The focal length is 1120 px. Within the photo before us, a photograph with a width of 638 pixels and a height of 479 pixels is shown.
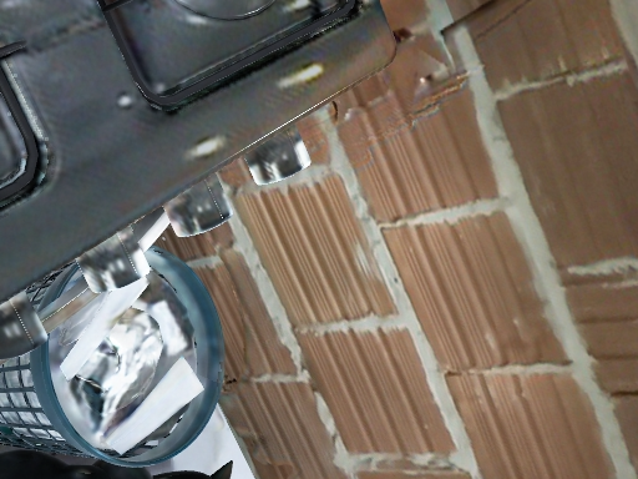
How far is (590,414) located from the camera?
1273 mm

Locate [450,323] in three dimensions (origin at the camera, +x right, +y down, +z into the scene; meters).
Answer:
(0.157, 0.100, 1.331)

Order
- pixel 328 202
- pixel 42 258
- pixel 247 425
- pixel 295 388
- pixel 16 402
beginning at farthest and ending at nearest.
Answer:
pixel 247 425
pixel 295 388
pixel 328 202
pixel 16 402
pixel 42 258

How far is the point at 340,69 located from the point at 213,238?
909 millimetres

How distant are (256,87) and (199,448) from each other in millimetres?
1141

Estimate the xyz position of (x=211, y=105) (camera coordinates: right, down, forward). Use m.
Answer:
(-0.052, -0.064, 0.537)

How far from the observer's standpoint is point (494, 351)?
131.1 centimetres

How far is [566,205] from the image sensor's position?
1.17 m

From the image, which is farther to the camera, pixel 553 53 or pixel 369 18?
pixel 553 53

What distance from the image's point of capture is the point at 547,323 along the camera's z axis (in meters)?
1.25

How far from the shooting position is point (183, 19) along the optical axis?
0.55 meters

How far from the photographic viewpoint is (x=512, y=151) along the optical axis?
46.15 inches

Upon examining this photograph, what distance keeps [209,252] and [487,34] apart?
555 millimetres

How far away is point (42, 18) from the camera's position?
1.551ft

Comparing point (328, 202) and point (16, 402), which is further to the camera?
point (328, 202)

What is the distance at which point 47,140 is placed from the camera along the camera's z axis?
0.47 metres

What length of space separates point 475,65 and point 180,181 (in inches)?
27.19
